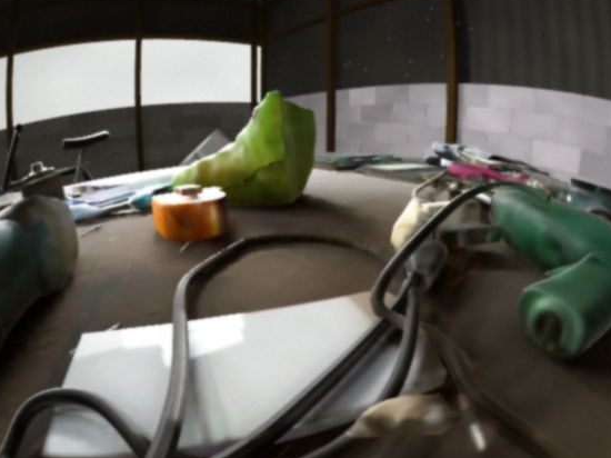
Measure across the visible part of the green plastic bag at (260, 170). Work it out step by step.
Real size ≈ 10.3 cm
Edges: (235, 141), (288, 202)
Size in the image = √((288 - 235)² + (202 - 141)²) = 81 px
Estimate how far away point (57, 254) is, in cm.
16.6
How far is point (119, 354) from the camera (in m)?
0.114
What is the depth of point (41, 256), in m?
0.154
